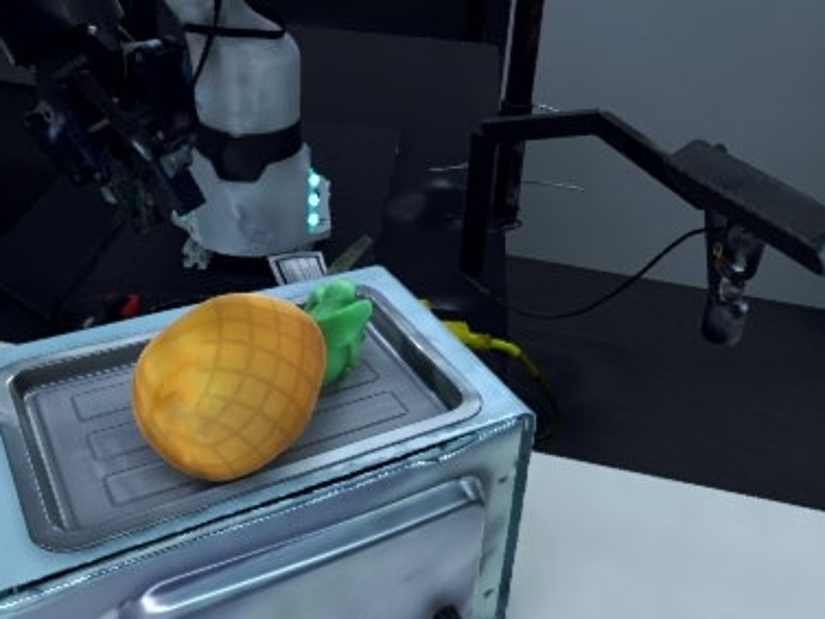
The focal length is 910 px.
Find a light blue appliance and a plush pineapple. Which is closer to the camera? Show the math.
Light blue appliance: pixel (366, 563), depth ≈ 45.7 cm
Plush pineapple: pixel (191, 381), depth ≈ 39.9 cm
Depths: 39.9 < 45.7
Closer to the camera: plush pineapple
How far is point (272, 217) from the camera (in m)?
1.003
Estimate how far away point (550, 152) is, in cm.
249.8
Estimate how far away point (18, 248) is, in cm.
107.5
